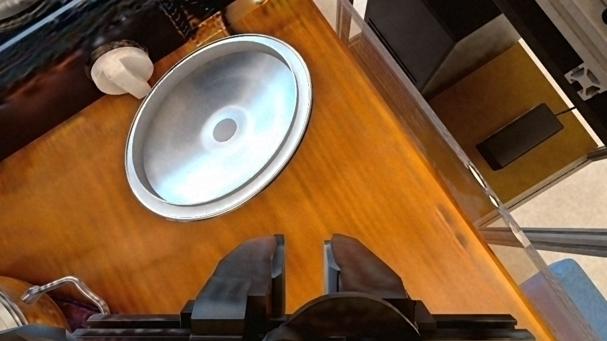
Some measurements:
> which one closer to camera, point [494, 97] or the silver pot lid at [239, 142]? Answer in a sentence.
Of point [494, 97] and the silver pot lid at [239, 142], the shallower in depth is the silver pot lid at [239, 142].
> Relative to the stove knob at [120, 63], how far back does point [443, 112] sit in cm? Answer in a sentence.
The additional distance from the camera to point [443, 112], beyond the stove knob at [120, 63], is 54.3 cm.
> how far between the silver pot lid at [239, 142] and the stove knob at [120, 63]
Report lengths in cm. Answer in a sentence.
Between the silver pot lid at [239, 142] and the stove knob at [120, 63], the distance is 6.4 cm.
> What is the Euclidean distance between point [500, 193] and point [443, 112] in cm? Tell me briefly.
The straight-line distance between point [500, 193] and point [443, 112] is 18.7 cm.
